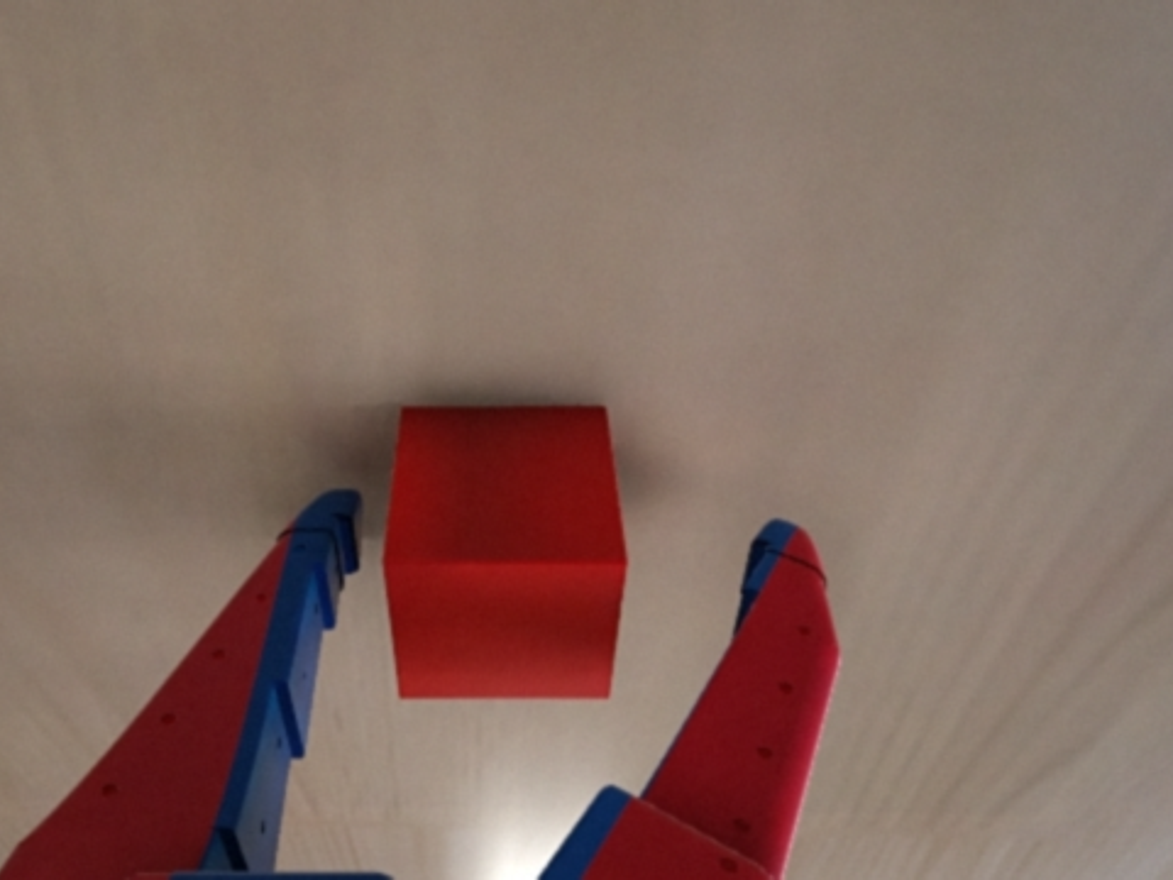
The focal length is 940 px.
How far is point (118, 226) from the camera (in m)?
0.120
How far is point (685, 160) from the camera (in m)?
0.114
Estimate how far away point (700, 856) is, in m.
0.082
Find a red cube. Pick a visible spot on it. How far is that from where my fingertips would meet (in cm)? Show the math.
Where the fingertips would meet: at (447, 497), depth ≈ 14.6 cm
Red cube: at (524, 504), depth ≈ 12.3 cm
Forward = object depth - fingertip depth = 12.3 - 14.6 = -2.3 cm
Right of the fingertips ≈ 1.1 cm
Down from the fingertips ≈ 0.0 cm
Straight-line distance = sqrt(forward^2 + right^2 + down^2) = sqrt((-2.3)^2 + 1.1^2 + 0.0^2) = 2.5 cm
